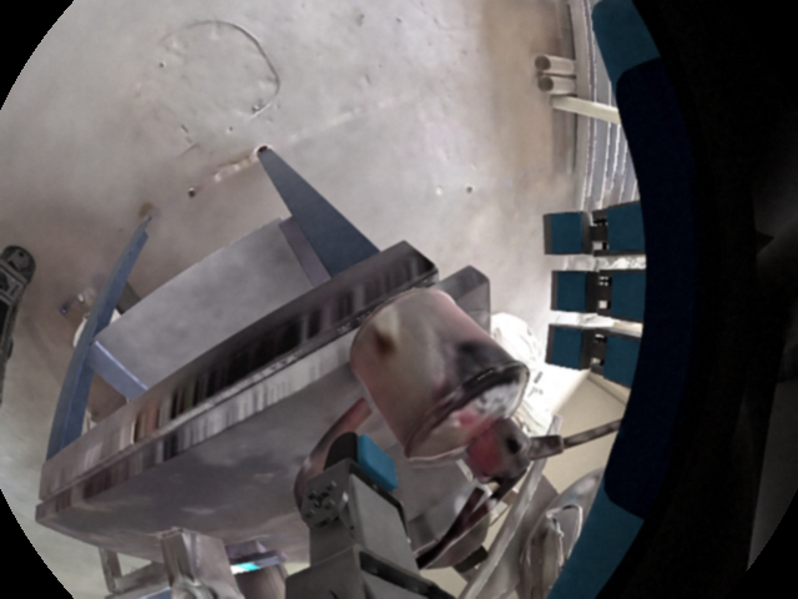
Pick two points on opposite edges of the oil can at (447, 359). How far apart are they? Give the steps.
Actual size ≈ 6.7 cm
Endpoints: (380, 414), (484, 330)
Size in pixels = √((484 - 380)² + (414 - 330)²) = 134 px
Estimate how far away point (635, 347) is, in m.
0.113
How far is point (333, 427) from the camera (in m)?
0.146
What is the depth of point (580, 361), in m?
0.151
